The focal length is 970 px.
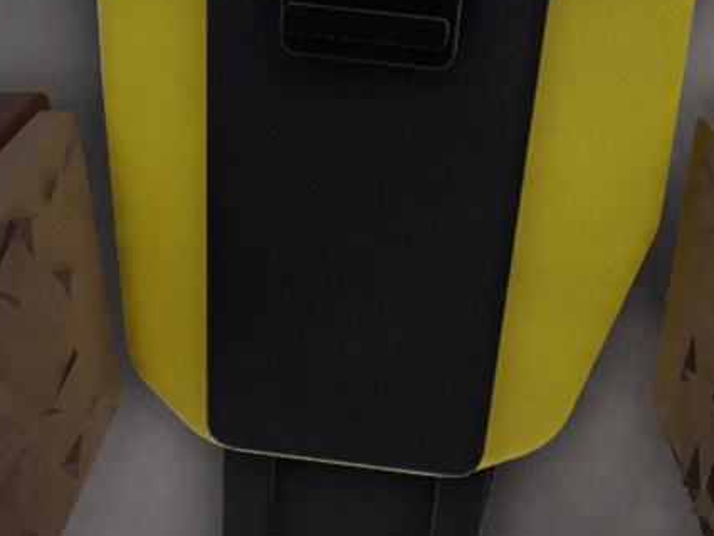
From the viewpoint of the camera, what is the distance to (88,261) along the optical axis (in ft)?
0.210

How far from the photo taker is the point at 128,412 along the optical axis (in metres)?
0.089

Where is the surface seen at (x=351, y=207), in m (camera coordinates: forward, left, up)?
(0.061, 0.000, 0.004)

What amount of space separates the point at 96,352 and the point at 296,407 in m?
0.014

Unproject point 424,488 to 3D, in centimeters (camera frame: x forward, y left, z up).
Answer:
(7.6, -0.5, -1.7)

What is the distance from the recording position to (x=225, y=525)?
7.8 cm

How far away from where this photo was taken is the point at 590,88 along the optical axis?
0.188 feet

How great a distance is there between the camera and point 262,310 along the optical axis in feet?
0.213

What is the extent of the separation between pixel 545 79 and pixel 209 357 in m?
0.029

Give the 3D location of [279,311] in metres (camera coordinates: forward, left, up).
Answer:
(0.065, 0.005, -0.003)

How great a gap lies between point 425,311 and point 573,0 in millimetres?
21

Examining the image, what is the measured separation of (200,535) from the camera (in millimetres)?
93

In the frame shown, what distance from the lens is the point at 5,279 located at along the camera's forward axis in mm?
50

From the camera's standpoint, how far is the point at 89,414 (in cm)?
6.5

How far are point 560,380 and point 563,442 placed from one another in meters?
0.020

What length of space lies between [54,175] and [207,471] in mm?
40

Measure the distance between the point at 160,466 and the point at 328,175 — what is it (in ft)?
0.137

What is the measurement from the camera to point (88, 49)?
0.076 metres
